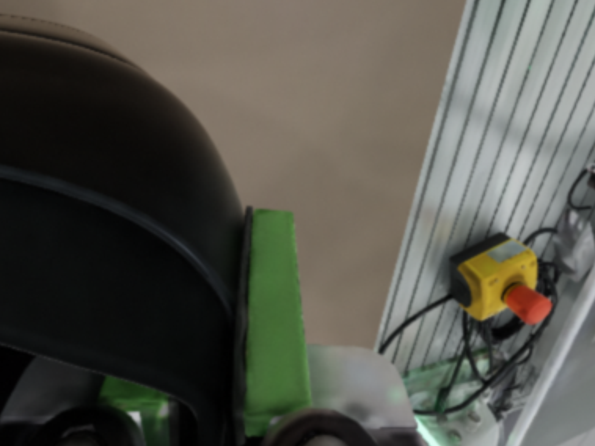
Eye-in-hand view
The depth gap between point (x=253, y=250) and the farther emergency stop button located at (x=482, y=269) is 49.6 centimetres.
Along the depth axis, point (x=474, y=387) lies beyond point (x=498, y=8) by 35.8 centimetres.
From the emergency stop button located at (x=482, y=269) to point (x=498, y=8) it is 28.5 centimetres.
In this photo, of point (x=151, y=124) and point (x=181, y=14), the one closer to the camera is point (x=151, y=124).
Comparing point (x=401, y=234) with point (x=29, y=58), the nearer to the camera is point (x=29, y=58).
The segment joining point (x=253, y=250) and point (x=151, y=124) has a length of 2.5 centimetres.
